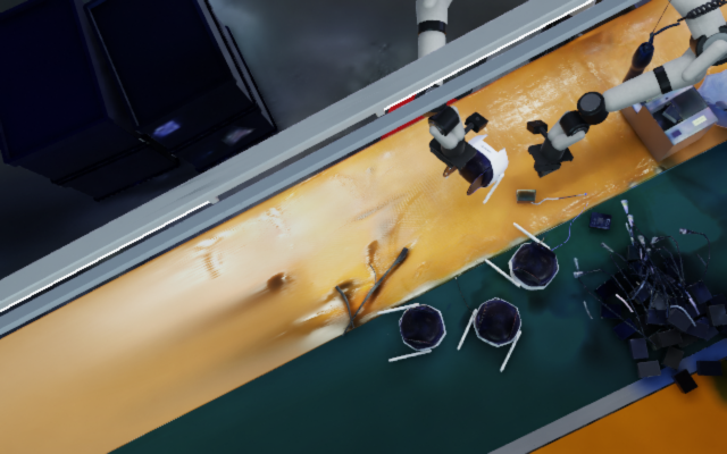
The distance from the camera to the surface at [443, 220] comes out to 1.86 meters.
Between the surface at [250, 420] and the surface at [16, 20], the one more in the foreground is the surface at [250, 420].
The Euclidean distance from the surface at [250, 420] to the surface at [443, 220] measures 0.79 meters.
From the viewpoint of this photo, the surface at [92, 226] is 2.84 meters away.
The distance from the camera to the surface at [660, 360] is 1.70 meters.
